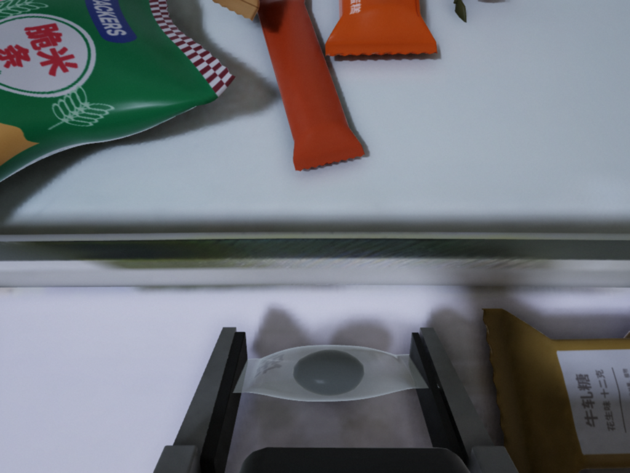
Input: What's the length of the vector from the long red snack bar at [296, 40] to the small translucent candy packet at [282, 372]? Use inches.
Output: around 6.1 in
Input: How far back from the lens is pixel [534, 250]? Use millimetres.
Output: around 129 mm
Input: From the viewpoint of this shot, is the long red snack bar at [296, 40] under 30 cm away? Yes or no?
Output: yes
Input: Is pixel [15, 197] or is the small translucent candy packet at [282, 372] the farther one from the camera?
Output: pixel [15, 197]
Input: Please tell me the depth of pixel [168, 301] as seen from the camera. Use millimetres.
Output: around 156 mm
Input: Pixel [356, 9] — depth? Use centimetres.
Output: around 20.0 cm
